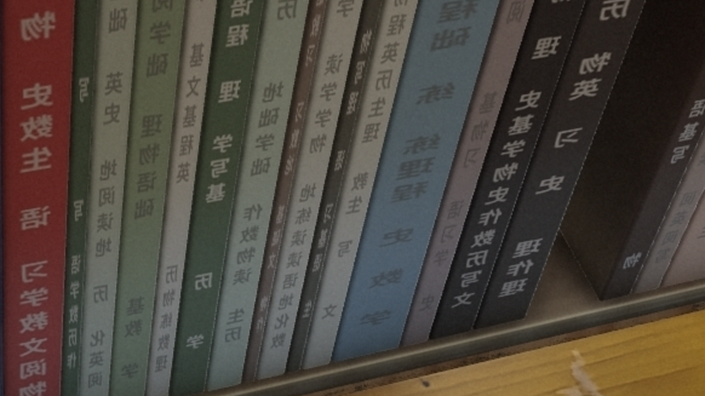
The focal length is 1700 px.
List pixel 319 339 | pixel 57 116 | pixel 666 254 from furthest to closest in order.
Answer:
pixel 666 254
pixel 319 339
pixel 57 116

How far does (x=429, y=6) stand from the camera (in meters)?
0.484

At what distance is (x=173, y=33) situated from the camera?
1.491ft

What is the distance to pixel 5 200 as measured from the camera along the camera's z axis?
1.579 feet

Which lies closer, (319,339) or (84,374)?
(84,374)

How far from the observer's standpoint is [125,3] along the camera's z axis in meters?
0.440

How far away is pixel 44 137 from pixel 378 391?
2.433 ft

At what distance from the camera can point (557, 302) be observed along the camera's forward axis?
65.0 cm

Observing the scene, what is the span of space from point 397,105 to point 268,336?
112 mm

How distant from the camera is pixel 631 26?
0.526 metres

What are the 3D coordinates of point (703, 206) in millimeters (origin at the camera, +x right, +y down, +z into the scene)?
(129, 3, 625)

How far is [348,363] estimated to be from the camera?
616 millimetres

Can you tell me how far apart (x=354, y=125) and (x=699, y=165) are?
150 mm

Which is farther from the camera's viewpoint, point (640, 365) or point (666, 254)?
point (640, 365)

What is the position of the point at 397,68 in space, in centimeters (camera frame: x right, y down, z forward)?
(1.3, -3.8, 50.0)

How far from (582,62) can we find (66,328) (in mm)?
183

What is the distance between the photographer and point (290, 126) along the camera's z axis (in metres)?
0.503
